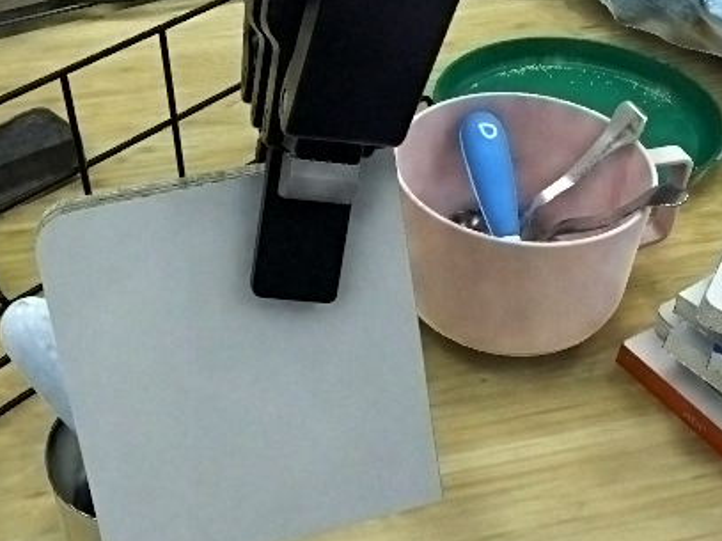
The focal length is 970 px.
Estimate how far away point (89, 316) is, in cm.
23.5
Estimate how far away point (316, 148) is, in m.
0.221
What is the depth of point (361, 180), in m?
0.245
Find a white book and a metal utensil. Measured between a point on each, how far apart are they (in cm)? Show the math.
White book: at (139, 307), depth: about 23.8 cm
Metal utensil: at (676, 196), depth: about 42.4 cm
Difference across the image: about 20.6 cm
Depth difference = 42.4 - 23.8 = 18.6 cm
Total distance = sqrt(difference across the image^2 + depth difference^2) = sqrt(20.6^2 + 18.6^2) = 27.8 cm
